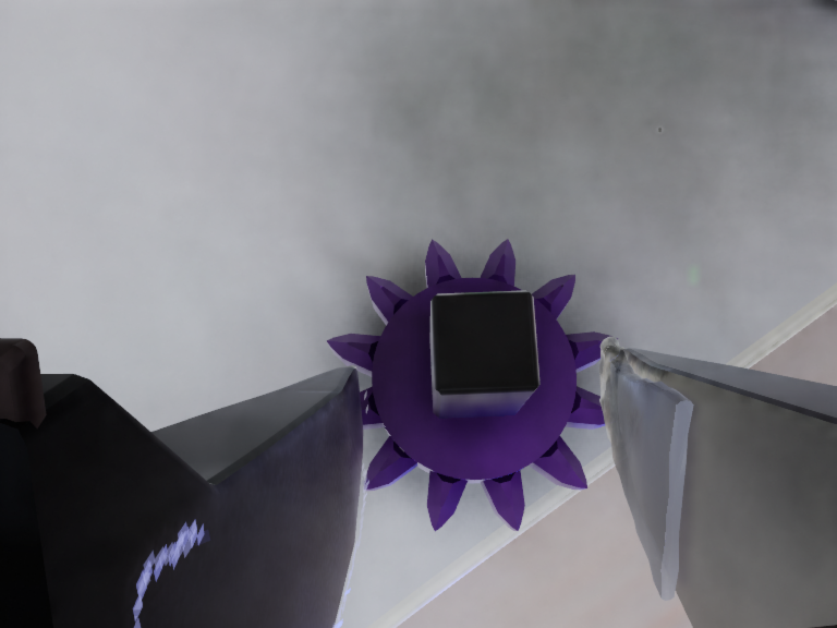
<question>In the wrist camera's image, what's the vertical gap between the spot at pixel (64, 172) and the gripper's pointing direction? Use centimeters. Tell me briefly.</question>
<answer>Should be 2.3 centimeters up.</answer>
<question>Before grasping the spot at pixel (116, 69), does the gripper need to go left? Reply YES or NO.</question>
<answer>YES.</answer>
<question>Horizontally speaking, is the spot at pixel (64, 172) right of the tool tip? Reply YES or NO.</question>
<answer>NO.</answer>
<question>Along the gripper's pointing direction, would the spot at pixel (64, 172) lie beyond a 10 centimeters advance? Reply YES or NO.</question>
<answer>NO.</answer>
<question>From the wrist camera, does the spot at pixel (598, 406) show up left or right of the gripper? Tell me briefly.</question>
<answer>The answer is right.</answer>
<question>Check the wrist cam and decide if the hand goes up or down to aim at the spot at pixel (116, 69). Tell me briefly.</question>
<answer>The answer is up.</answer>
<question>How far is it, along the gripper's heading, from the fingertips to the spot at pixel (116, 69)? Use centimeters. Tell me briefly.</question>
<answer>8.6 centimeters more.</answer>
